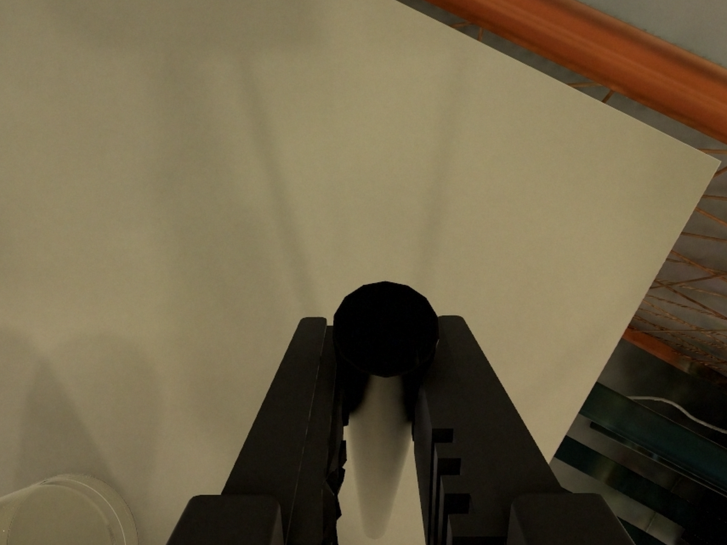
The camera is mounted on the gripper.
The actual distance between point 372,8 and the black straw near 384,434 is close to 355mm.
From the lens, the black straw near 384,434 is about 68mm away.
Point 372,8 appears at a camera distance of 354mm.
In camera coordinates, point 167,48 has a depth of 364mm.
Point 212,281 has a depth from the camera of 338mm.
